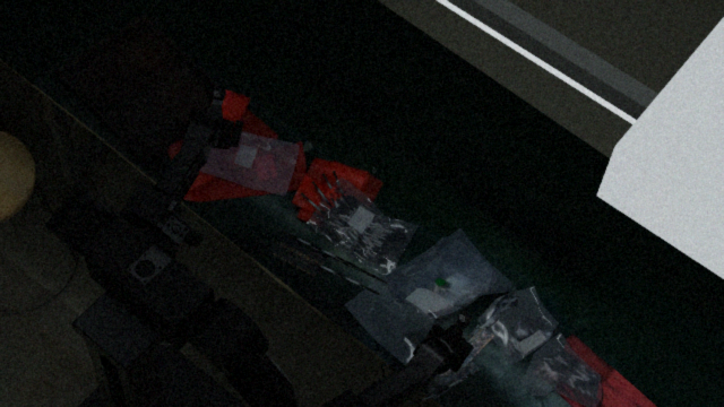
From the look of it, the large clear bag at (417, 289) is 10 feet from the camera.
From the viewpoint of this photo, the large red sheet at (206, 190) is 11 feet away.
The crumpled red sheet at (356, 178) has a depth from the camera of 11 feet.
